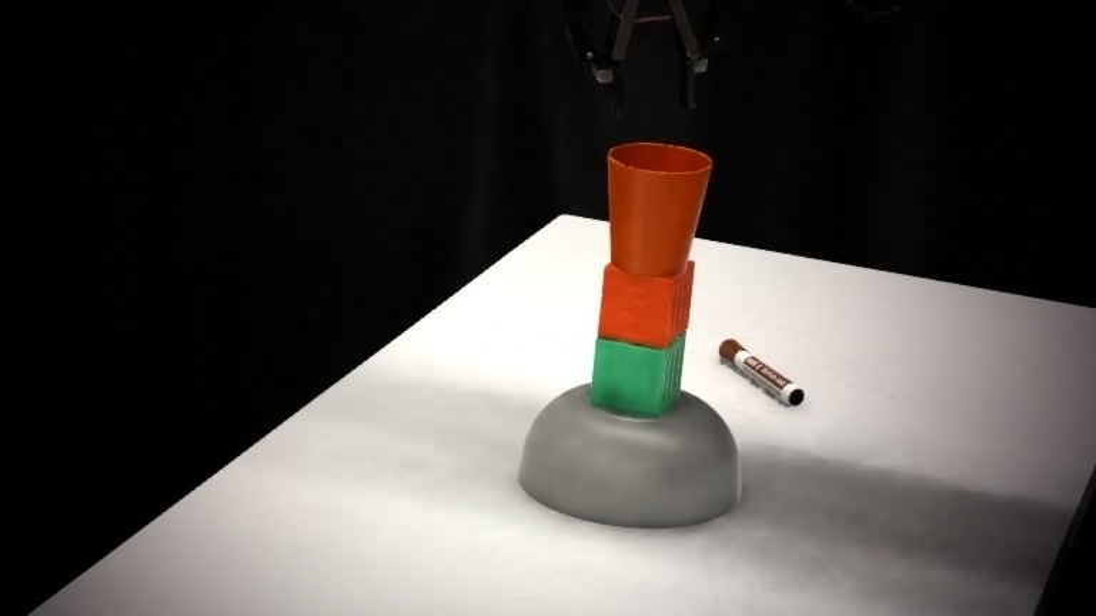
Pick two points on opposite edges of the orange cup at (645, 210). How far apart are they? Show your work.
Real size ~ 6.7 cm
Edges: (609, 210), (700, 210)
Size in pixels = 700 - 609 = 91 px
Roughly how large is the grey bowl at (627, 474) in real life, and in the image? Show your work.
Real size ~ 16.5 cm
Edges: (522, 448), (740, 465)
Size in pixels = sqrt((740 - 522)**2 + (465 - 448)**2) = 219 px
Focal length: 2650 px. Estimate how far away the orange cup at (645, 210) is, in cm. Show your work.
Depth = focal length * real size / size in pixels = 2650 * 6.7 / 91 = 195.1 cm
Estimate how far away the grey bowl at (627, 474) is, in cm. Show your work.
Depth = focal length * real size / size in pixels = 2650 * 16.5 / 219 = 199.7 cm
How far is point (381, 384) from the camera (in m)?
2.195
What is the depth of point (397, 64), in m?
2.944
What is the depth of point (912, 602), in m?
1.868
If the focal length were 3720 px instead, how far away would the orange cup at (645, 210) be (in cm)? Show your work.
Depth = focal length * real size / size in pixels = 3720 * 6.7 / 91 = 273.9 cm
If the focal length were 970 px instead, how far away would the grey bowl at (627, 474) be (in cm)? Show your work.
Depth = focal length * real size / size in pixels = 970 * 16.5 / 219 = 73.1 cm
